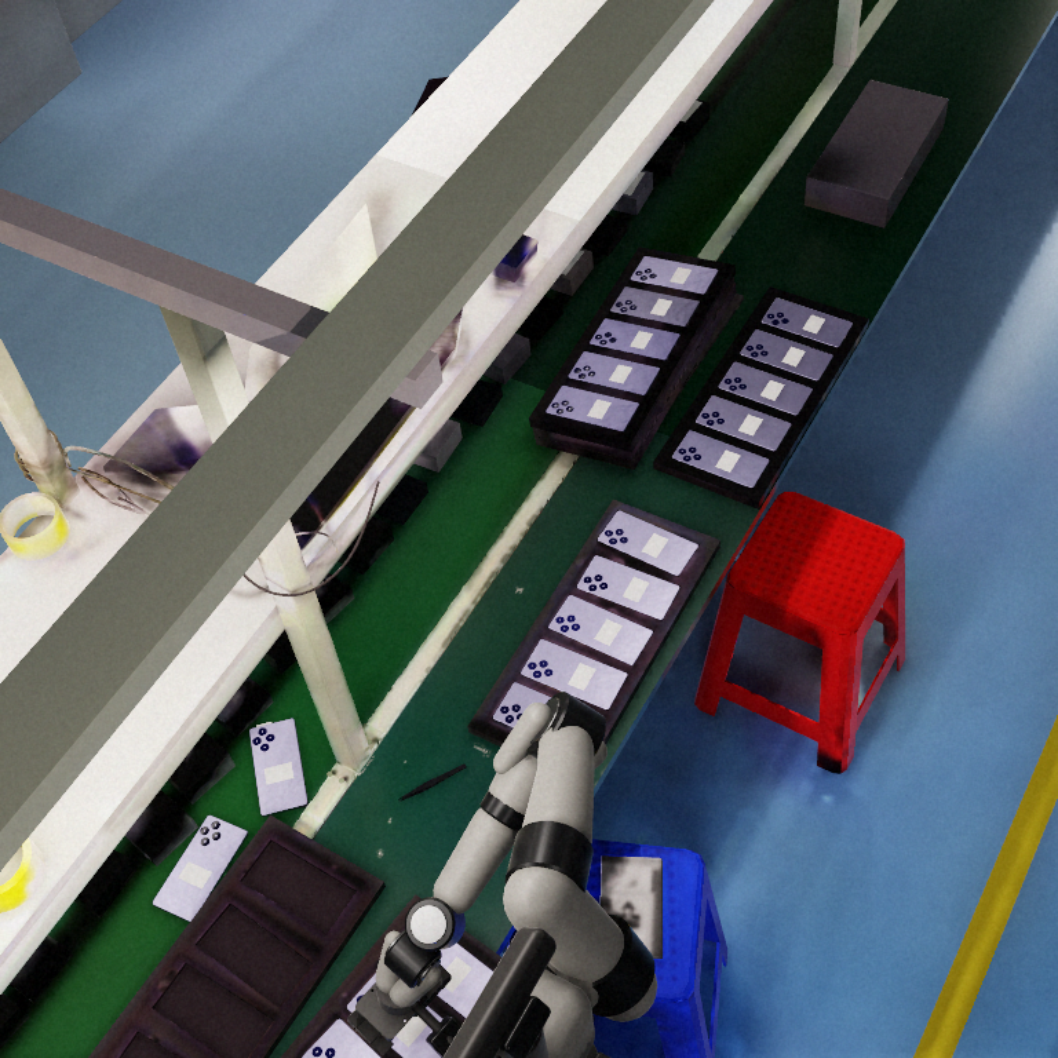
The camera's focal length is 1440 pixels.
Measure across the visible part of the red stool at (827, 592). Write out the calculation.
True size ≈ 47.7 cm
Opposite edges: (768, 718), (863, 519)
Size in pixels = √((863 - 768)² + (718 - 519)²) = 221 px
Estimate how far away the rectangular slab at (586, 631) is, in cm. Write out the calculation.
True size ≈ 21.3 cm
Opposite edges: (545, 605), (648, 671)
Size in pixels = √((648 - 545)² + (671 - 605)²) = 122 px
Depth = focal length · true size / size in pixels = 1440 · 21.3 / 122 = 251.4 cm
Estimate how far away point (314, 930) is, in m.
2.095
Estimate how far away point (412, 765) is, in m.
2.270
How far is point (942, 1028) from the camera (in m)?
2.718
